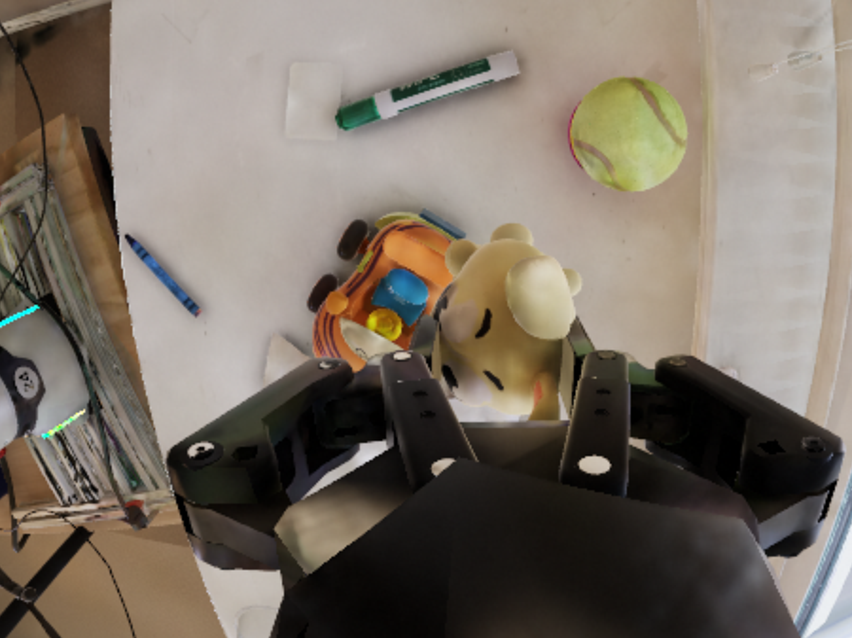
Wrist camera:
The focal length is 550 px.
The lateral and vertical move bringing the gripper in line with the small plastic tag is 0.118 metres left and 0.079 metres up.
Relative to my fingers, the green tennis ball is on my right.
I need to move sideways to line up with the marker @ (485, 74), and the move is 0.002 metres left.
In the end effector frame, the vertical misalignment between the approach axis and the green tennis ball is 0.068 metres up.
